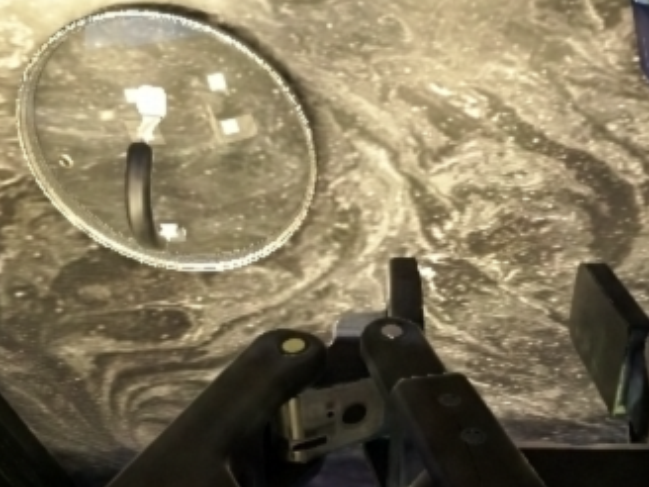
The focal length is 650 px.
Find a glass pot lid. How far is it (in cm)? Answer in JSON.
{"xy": [167, 153], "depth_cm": 34.8}
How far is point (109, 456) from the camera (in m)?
0.584
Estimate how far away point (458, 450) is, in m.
0.087
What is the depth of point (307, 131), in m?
0.353
